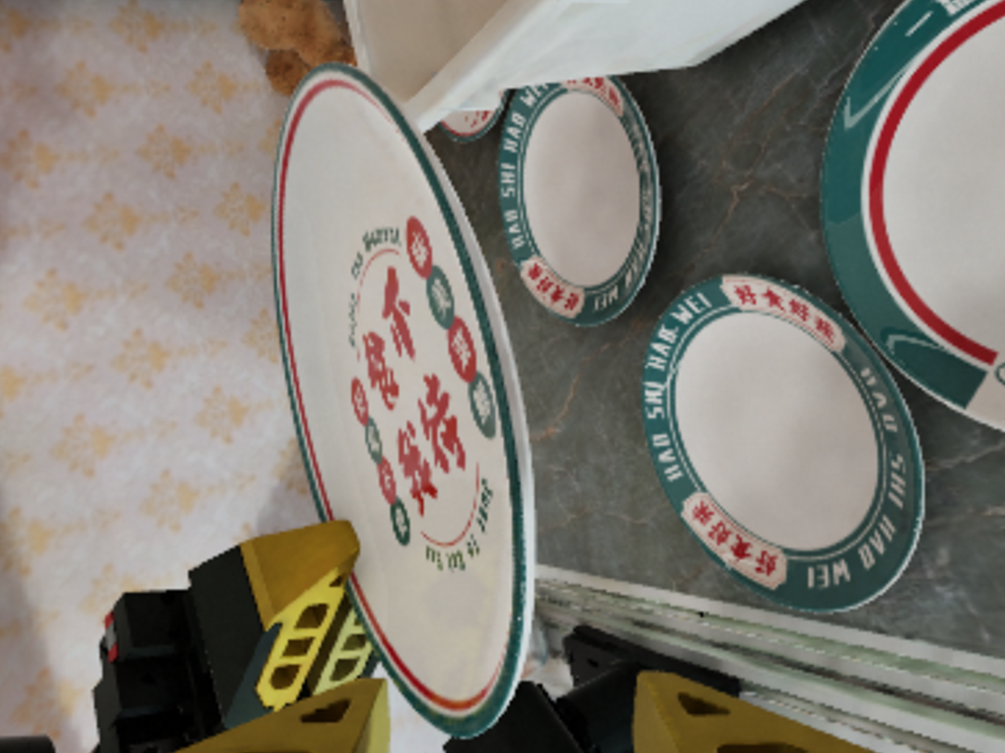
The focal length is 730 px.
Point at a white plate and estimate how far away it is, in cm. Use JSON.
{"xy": [419, 413], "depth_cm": 20.6}
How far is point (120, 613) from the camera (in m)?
0.270
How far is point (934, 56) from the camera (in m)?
0.285
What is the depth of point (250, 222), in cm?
79.9
